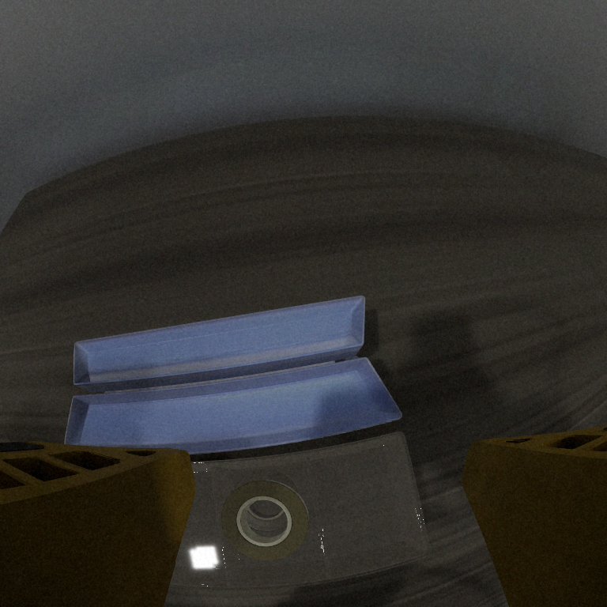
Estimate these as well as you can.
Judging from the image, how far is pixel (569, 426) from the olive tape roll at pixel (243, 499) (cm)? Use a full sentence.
From pixel (569, 426) to the olive tape roll at pixel (243, 499) it is 34.7 cm.
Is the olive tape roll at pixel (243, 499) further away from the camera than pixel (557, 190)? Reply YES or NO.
NO
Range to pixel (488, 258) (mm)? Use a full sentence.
Along the camera's viewing axis, pixel (488, 258) is 358 mm out.
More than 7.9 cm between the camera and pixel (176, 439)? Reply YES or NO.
YES
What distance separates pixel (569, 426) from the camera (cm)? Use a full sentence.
Looking through the camera, pixel (569, 426) is about 22.5 cm away.
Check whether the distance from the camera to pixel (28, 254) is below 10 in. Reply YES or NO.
NO
